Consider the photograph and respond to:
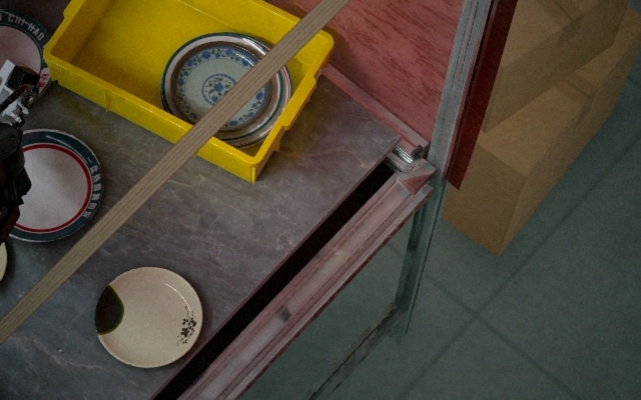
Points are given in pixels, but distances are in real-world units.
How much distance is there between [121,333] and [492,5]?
708mm

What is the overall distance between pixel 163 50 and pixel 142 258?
0.339m

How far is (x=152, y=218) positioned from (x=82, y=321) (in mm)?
186

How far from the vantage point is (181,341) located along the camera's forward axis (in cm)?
260.3

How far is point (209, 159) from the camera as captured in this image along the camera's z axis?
271.9 cm

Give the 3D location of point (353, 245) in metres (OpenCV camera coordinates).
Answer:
(0.048, 0.067, 2.738)

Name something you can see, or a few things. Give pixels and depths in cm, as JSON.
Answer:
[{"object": "cream plate", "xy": [150, 315], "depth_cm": 262.0}]

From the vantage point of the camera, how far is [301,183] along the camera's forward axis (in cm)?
272.2

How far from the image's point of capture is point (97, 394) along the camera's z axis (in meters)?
2.573

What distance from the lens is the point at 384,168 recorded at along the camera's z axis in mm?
2822

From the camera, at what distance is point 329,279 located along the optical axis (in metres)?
2.714

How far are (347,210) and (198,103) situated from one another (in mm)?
276

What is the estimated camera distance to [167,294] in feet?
8.639

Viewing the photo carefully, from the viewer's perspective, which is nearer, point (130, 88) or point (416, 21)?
point (416, 21)

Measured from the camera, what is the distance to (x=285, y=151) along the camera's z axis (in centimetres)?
274.2

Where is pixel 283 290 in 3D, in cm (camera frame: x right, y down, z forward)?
(-5.3, 13.2, 270.3)

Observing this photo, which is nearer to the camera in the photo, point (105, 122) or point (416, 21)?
point (416, 21)
